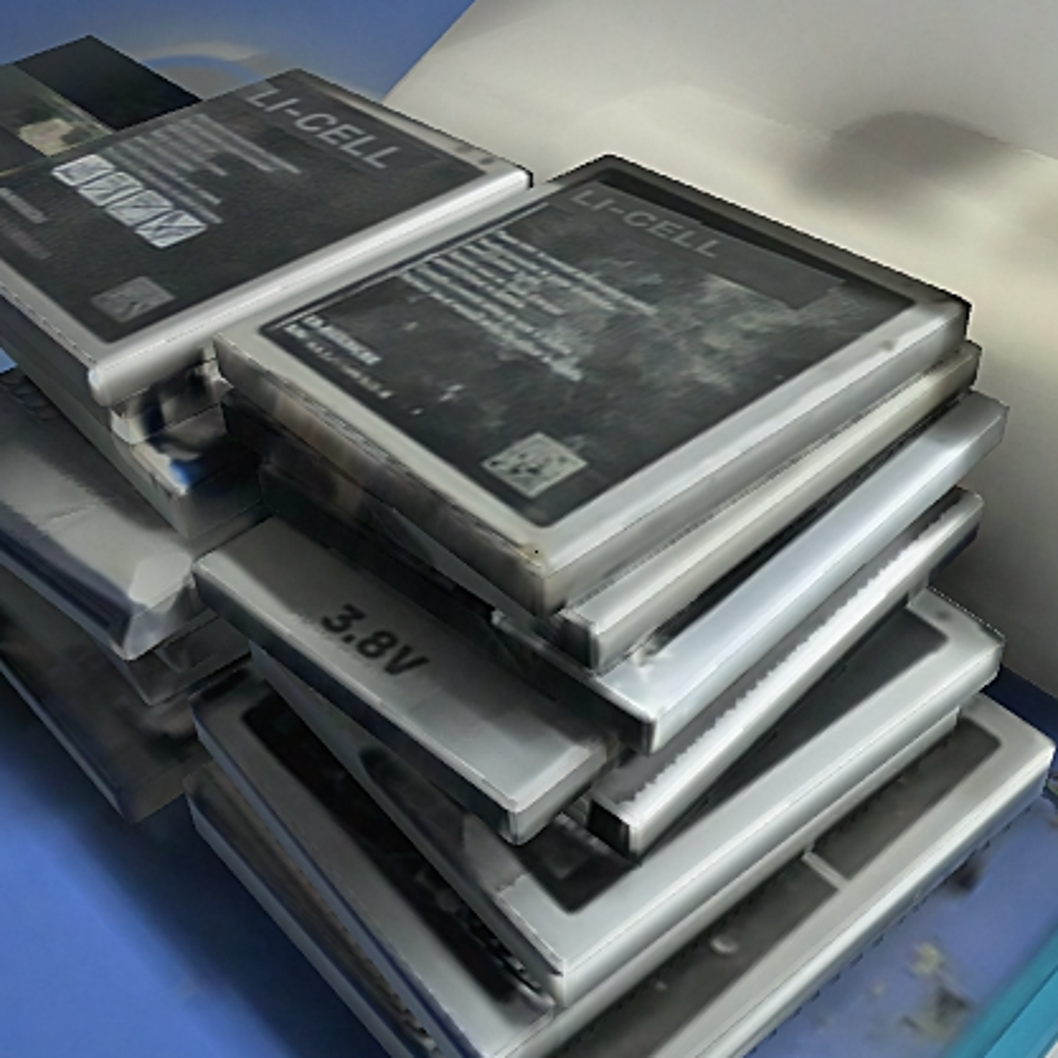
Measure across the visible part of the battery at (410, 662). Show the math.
True span ≈ 1.3 cm
Opposite edges: (365, 727), (440, 619)
Apparent span = √((440 − 365)² + (727 − 619)²) = 131 px
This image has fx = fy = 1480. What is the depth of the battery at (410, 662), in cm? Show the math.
Distance from the camera = focal length × true span ÷ apparent span = 1480 × 1.3 ÷ 131 = 14.7 cm
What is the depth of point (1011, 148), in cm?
20.3
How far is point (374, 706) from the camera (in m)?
0.137
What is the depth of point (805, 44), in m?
0.230
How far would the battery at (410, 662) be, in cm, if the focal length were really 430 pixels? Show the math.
Distance from the camera = focal length × true span ÷ apparent span = 430 × 1.3 ÷ 131 = 4.3 cm
